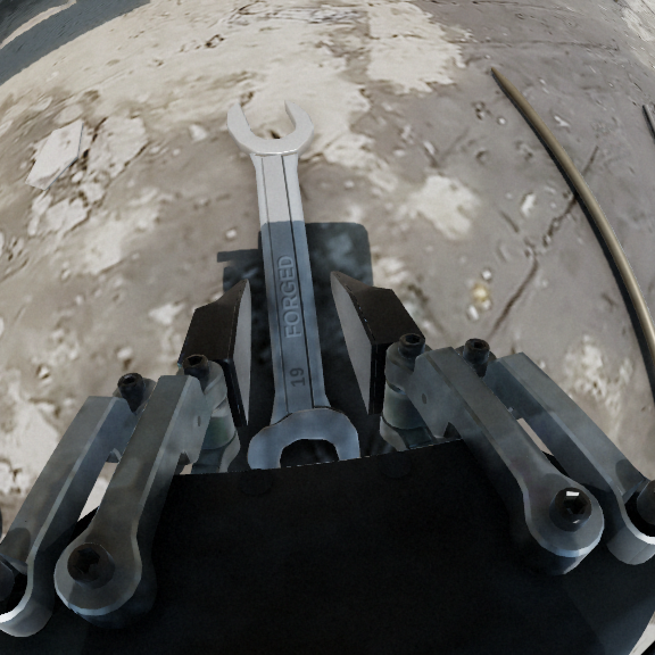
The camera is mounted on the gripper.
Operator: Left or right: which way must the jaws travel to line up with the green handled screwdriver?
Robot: right
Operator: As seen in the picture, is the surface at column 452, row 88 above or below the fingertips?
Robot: above
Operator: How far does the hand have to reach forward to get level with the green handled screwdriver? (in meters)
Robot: 0.039
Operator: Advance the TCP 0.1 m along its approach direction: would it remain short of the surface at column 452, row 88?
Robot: no
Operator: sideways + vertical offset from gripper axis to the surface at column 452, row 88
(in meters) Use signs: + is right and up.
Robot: +0.091, +0.085
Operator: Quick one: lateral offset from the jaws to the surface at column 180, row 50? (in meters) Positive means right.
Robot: -0.061
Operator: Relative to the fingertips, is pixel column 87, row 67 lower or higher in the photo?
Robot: higher
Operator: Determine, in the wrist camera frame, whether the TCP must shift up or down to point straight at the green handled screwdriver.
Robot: up
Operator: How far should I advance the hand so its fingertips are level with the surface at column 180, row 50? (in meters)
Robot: 0.122
